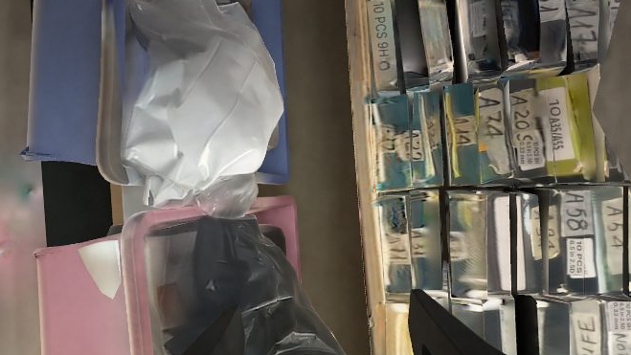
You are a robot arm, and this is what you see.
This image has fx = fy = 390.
(1) Of the surface at (629, 23) and the blue basket seen at (80, 80), which one is farther from the camera?
Solution: The more distant is the blue basket seen at (80, 80).
(2) Depth to the white plastic bag seen at (172, 39), please. A rough figure will do.
Solution: Somewhere near 36 centimetres.
(3) When you look at this picture and think about how far things are from the camera, which would you say is nearer, the surface at (497, 344) or the surface at (59, 234)?
Solution: It looks like the surface at (497, 344) is nearer.
(4) distance camera the surface at (599, 71)
A rough figure will do.
Solution: Somewhere near 32 centimetres.
(5) please estimate depth for the surface at (243, 226)
A rough figure will do.
Solution: Somewhere near 43 centimetres.
